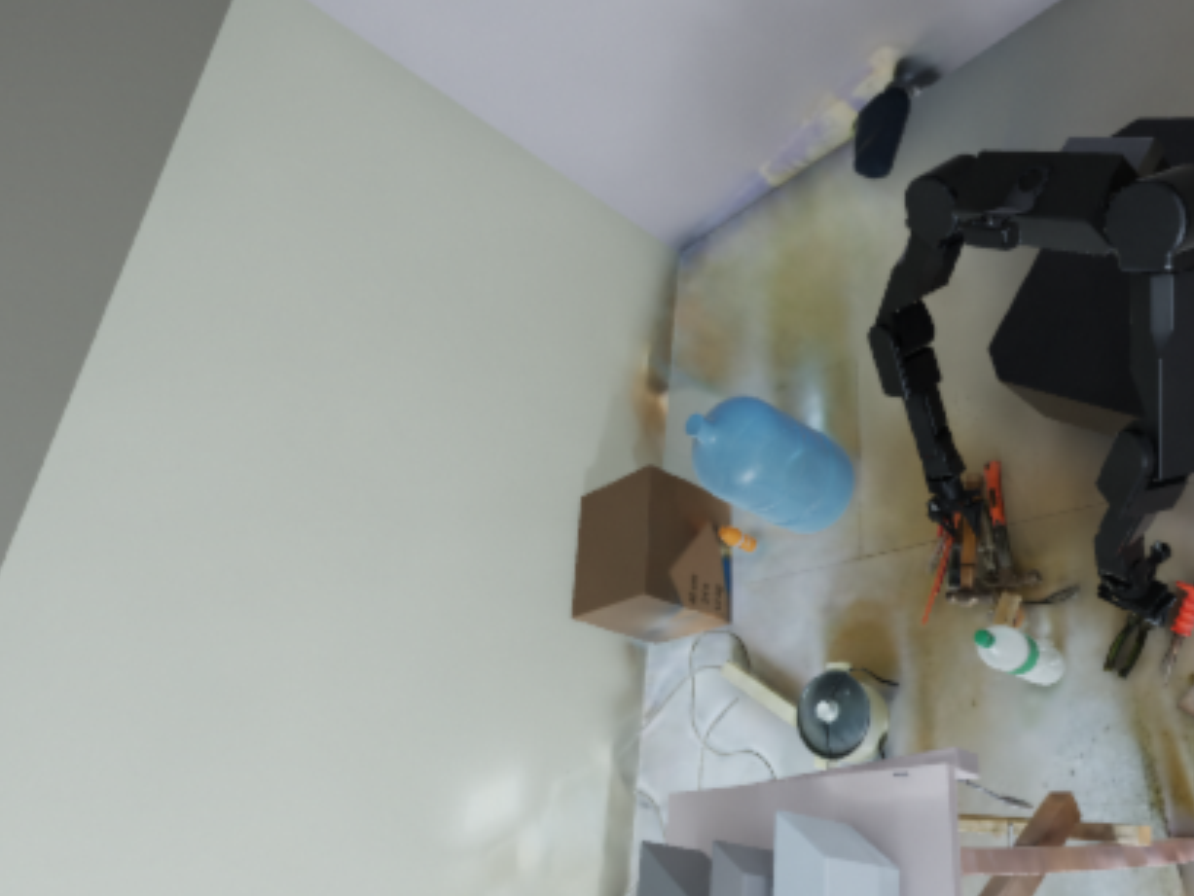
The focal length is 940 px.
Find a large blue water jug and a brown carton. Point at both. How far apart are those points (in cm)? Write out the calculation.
Large blue water jug: pixel (745, 459), depth ≈ 227.3 cm
Brown carton: pixel (667, 529), depth ≈ 259.0 cm
Offset across the image ≈ 25.3 cm
Depth offset = 259.0 - 227.3 = 31.7 cm
Straight-line distance = √(offset across the image² + depth offset²) = √(25.3² + 31.7²) = 40.6 cm
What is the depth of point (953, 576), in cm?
213.8
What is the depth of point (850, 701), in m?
2.112
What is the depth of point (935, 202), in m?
1.652
